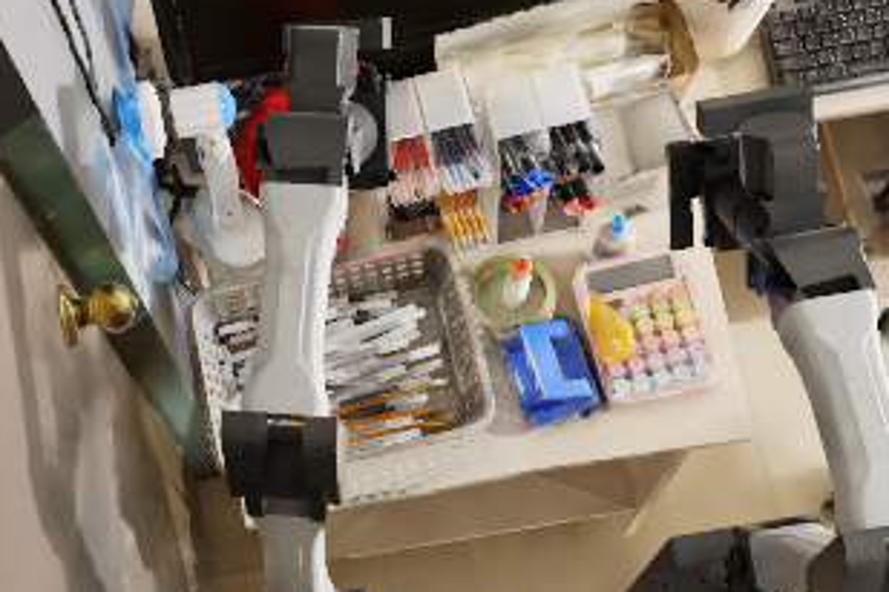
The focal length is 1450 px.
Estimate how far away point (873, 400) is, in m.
1.06
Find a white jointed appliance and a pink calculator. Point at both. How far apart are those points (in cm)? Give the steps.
White jointed appliance: at (237, 222), depth ≈ 154.2 cm
Pink calculator: at (677, 329), depth ≈ 152.9 cm
Gap in the image plane ≈ 47.9 cm
Depth gap = 154.2 − 152.9 = 1.3 cm
Distance = √(gap in the image plane² + depth gap²) = √(47.9² + 1.3²) = 47.9 cm
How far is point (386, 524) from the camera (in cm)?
207.3
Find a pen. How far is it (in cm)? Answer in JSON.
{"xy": [349, 331], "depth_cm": 156.1}
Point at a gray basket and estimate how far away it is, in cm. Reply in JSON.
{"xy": [470, 418], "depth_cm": 152.0}
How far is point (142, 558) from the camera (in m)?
1.60
